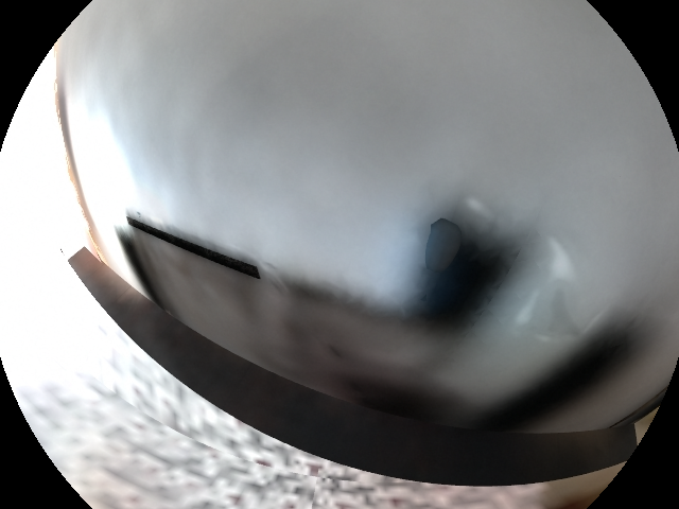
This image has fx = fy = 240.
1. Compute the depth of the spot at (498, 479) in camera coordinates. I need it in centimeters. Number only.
61.0
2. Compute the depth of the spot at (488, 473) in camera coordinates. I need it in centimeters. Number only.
65.0
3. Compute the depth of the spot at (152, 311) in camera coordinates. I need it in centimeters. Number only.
123.8
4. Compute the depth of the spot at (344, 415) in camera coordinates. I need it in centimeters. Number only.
93.9
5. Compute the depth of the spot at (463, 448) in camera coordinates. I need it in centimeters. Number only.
78.2
